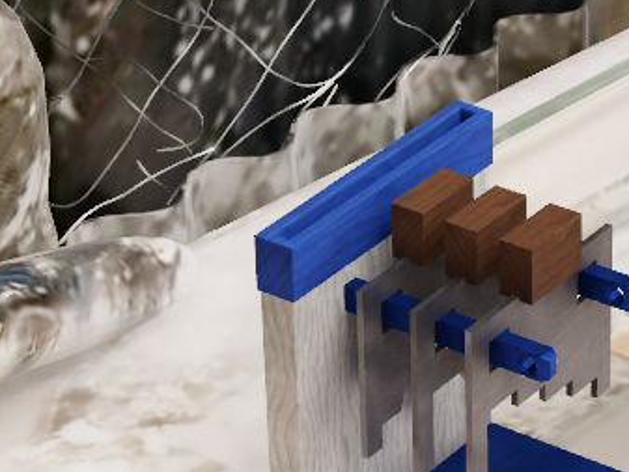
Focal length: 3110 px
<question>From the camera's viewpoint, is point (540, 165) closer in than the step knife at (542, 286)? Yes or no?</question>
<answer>No</answer>
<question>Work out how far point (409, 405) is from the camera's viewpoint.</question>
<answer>1.259 meters</answer>
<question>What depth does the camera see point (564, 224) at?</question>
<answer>1.163 meters</answer>
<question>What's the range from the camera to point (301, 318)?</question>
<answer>1.175 meters</answer>
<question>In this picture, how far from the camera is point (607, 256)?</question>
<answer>1.209 meters</answer>
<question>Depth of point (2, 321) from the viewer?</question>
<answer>1.295 meters</answer>
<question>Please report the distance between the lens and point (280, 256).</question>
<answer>1.160 meters</answer>
